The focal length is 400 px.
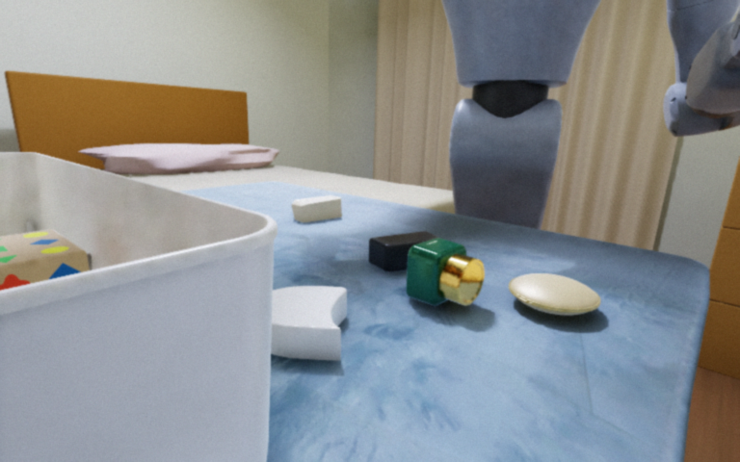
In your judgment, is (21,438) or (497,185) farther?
(497,185)

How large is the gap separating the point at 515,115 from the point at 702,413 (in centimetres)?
121.0

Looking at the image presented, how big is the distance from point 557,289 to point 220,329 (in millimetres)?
223

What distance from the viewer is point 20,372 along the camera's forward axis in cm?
7.1

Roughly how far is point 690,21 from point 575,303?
1.986 ft

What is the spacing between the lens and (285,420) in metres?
0.16

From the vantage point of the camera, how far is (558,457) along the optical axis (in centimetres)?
14.9

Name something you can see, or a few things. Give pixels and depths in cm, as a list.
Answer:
- round case (543, 285): 26.4 cm
- green bottle (427, 269): 26.2 cm

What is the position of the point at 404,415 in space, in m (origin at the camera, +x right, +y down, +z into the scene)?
(0.014, 0.078, 0.169)

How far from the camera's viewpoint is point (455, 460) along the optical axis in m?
0.15

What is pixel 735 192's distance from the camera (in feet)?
4.27

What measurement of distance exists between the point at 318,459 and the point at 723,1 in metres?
0.78

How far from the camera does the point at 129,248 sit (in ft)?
0.65

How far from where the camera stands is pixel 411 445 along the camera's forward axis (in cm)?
15.3

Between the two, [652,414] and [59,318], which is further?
[652,414]

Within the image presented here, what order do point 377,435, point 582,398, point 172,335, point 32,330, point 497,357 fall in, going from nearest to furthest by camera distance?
1. point 32,330
2. point 172,335
3. point 377,435
4. point 582,398
5. point 497,357

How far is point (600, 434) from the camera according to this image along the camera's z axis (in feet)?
0.53

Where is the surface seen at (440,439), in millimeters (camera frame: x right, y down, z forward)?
(28, 81, 157)
